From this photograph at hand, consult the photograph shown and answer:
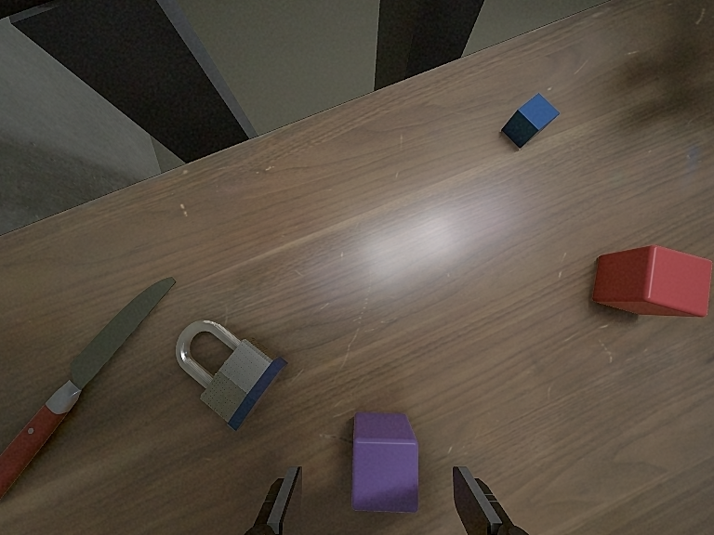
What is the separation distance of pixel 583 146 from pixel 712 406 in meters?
0.235

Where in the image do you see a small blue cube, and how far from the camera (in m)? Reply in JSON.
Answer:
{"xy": [539, 115], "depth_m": 0.205}

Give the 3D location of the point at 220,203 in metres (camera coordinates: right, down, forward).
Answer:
(-0.123, -0.057, 0.224)

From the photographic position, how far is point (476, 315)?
0.207 meters

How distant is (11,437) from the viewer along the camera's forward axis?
198 millimetres

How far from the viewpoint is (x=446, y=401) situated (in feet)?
0.650

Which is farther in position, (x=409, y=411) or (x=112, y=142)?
(x=112, y=142)

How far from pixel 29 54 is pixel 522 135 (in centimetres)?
135.2

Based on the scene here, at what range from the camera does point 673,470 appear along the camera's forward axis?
0.621ft

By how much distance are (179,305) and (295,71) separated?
145.0cm

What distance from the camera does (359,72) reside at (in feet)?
4.039

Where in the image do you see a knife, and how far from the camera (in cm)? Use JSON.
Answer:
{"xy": [99, 355], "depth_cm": 20.1}

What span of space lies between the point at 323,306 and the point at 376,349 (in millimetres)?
56

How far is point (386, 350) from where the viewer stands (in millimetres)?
204

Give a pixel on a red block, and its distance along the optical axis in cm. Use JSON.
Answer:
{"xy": [648, 276], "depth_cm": 17.0}

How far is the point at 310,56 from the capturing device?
1247 millimetres

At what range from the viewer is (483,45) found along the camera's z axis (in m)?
1.245

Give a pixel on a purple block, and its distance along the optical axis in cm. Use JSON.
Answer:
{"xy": [390, 437], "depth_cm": 16.0}

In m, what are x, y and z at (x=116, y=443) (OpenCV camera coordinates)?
(-0.191, 0.140, 0.196)

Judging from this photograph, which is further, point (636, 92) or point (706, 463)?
point (636, 92)
